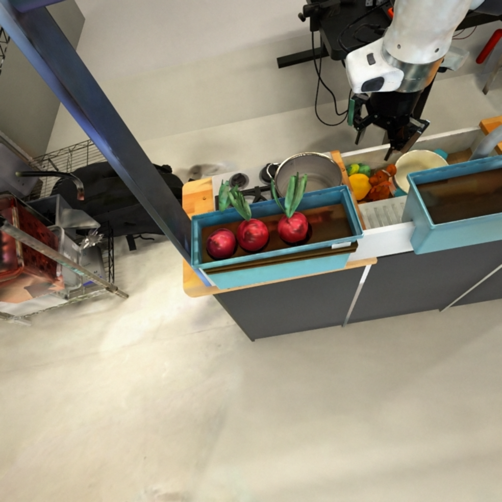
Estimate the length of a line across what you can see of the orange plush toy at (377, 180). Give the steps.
Physical span ≈ 4.7 cm
Edges: (369, 178), (390, 184)
Span in the image = √((390 − 369)² + (184 − 178)²) = 22 px
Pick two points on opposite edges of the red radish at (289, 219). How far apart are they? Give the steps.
Physical span ≈ 9.6 cm
Edges: (289, 180), (289, 242)
Span in the image = 242 − 180 = 62 px
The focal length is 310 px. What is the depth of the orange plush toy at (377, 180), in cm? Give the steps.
Distance = focal length × physical span / span in the image = 310 × 4.7 / 22 = 66.2 cm
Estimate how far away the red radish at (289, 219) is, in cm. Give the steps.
Distance = focal length × physical span / span in the image = 310 × 9.6 / 62 = 48.0 cm
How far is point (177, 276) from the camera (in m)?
1.314
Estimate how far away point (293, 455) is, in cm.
96.3
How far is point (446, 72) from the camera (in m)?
1.585
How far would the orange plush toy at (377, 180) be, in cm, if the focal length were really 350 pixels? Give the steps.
Distance = focal length × physical span / span in the image = 350 × 4.7 / 22 = 74.8 cm
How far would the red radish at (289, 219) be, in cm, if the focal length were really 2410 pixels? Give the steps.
Distance = focal length × physical span / span in the image = 2410 × 9.6 / 62 = 373.2 cm
